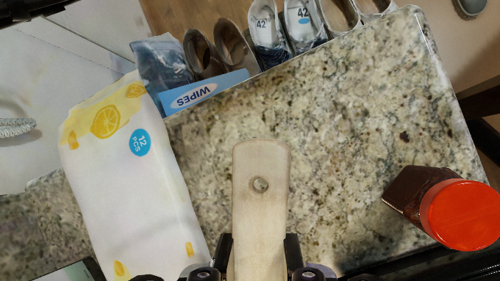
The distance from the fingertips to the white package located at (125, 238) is 284 mm.
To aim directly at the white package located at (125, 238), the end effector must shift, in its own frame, down.
